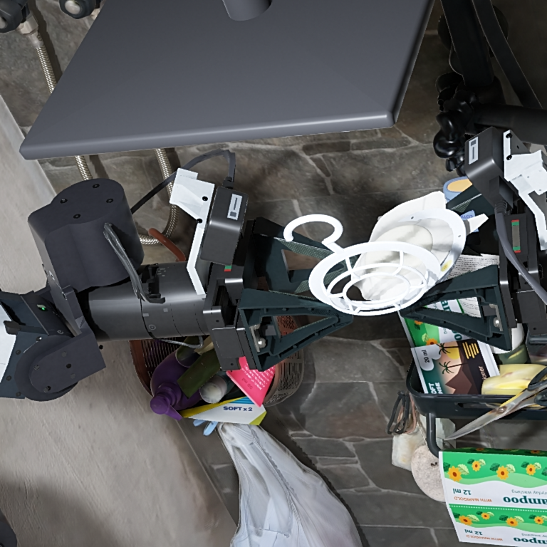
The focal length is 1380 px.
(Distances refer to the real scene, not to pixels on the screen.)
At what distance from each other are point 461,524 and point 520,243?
1.996ft

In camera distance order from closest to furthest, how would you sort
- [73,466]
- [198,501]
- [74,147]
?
[74,147]
[73,466]
[198,501]

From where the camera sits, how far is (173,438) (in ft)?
6.03

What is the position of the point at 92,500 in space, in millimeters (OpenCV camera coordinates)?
(-214, 269, 1638)

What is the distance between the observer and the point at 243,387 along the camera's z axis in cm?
153.0

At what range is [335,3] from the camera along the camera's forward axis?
779 millimetres

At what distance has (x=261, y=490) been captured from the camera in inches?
63.99

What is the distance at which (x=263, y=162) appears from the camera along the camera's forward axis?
1.47 meters

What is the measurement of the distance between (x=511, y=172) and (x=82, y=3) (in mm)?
529

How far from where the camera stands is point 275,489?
1625 mm

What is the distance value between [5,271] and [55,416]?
0.611 ft

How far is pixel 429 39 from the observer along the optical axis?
1295 mm

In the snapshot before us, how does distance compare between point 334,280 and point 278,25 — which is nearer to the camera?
point 278,25

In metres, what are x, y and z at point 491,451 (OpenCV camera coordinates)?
(0.227, 0.185, 1.440)

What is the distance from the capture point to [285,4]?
2.612ft

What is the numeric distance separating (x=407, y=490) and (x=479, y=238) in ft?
2.77

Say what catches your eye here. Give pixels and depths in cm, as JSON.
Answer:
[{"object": "scissors", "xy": [517, 404], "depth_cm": 140.6}, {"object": "green pouch", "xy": [191, 384], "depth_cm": 154.5}]
